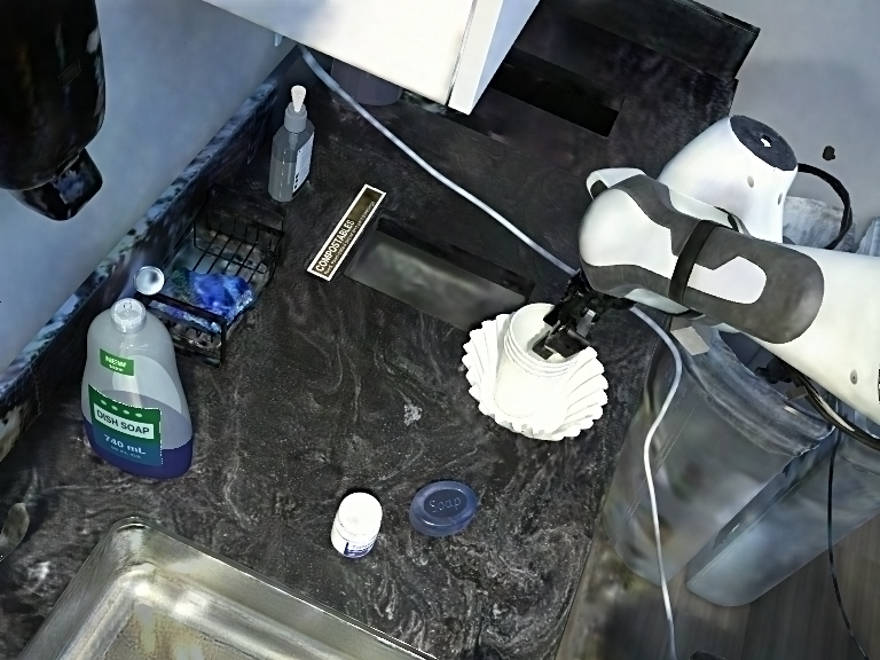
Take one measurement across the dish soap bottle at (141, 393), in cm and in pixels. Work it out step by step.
Physical size ≈ 10.4 cm
Endpoints: (81, 393), (184, 393)
Size in pixels = 184 − 81 = 103 px
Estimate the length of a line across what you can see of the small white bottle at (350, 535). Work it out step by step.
Physical size ≈ 4.5 cm
Endpoints: (332, 529), (373, 543)
Size in pixels = √((373 − 332)² + (543 − 529)²) = 43 px
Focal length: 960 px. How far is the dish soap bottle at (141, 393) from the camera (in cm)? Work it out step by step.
Distance = focal length × physical size ÷ size in pixels = 960 × 10.4 ÷ 103 = 96.9 cm
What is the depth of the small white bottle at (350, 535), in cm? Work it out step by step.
Distance = focal length × physical size ÷ size in pixels = 960 × 4.5 ÷ 43 = 100.5 cm
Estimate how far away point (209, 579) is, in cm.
105.0
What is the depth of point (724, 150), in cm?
79.8
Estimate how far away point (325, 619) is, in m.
1.005
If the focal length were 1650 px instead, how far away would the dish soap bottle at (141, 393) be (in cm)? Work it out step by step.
Distance = focal length × physical size ÷ size in pixels = 1650 × 10.4 ÷ 103 = 166.6 cm
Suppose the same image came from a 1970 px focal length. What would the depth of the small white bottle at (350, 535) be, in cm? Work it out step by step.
Distance = focal length × physical size ÷ size in pixels = 1970 × 4.5 ÷ 43 = 206.2 cm
